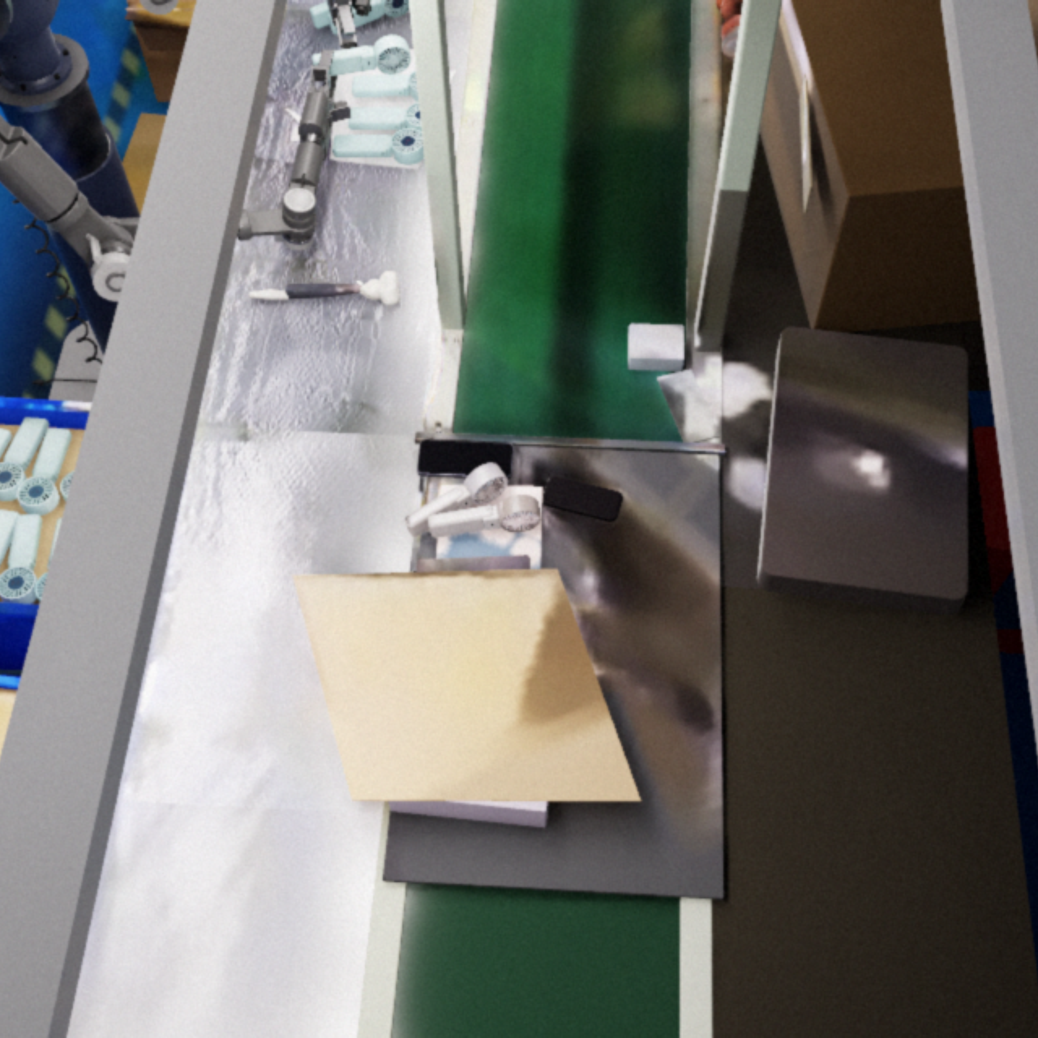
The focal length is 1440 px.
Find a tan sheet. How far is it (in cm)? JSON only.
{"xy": [461, 694], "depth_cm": 209.6}
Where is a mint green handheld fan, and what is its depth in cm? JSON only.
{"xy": [391, 49], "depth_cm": 262.9}
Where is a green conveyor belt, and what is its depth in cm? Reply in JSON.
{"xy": [591, 266], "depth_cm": 262.0}
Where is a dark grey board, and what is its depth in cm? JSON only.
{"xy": [628, 591], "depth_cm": 226.2}
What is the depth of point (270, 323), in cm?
254.9
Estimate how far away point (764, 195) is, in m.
2.70
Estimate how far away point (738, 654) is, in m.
2.22
